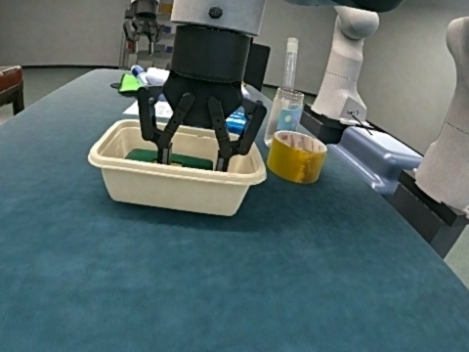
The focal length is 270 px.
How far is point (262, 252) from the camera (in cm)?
25.5
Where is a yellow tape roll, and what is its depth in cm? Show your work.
Pixel: (292, 152)
Endpoints: (270, 148), (322, 166)
Size in pixels = √((322 − 270)² + (166 − 148)²) = 55 px
Real size ≈ 8.6 cm
Depth = focal length × real size ÷ size in pixels = 270 × 8.6 ÷ 55 = 42.2 cm
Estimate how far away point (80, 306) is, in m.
0.158
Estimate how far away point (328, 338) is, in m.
0.176
